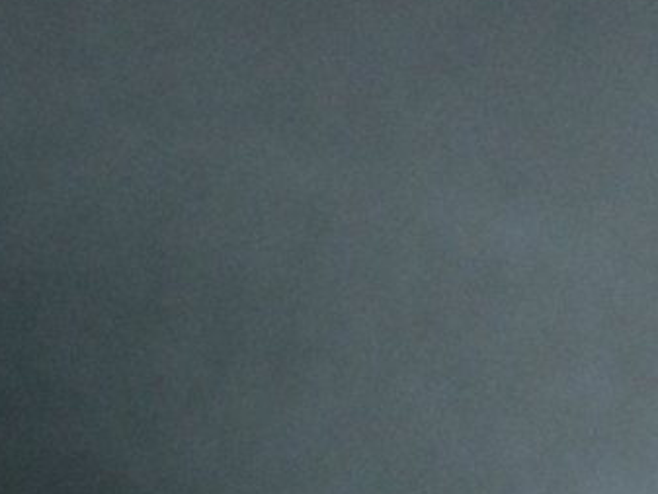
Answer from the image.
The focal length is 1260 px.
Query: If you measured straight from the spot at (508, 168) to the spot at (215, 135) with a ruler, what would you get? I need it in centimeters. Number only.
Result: 5.4
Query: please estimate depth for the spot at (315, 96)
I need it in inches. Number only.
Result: 9.3
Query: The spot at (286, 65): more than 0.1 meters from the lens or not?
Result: Yes
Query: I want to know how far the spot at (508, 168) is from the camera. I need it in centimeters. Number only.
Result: 22.8
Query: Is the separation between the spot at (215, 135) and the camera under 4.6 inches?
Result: No
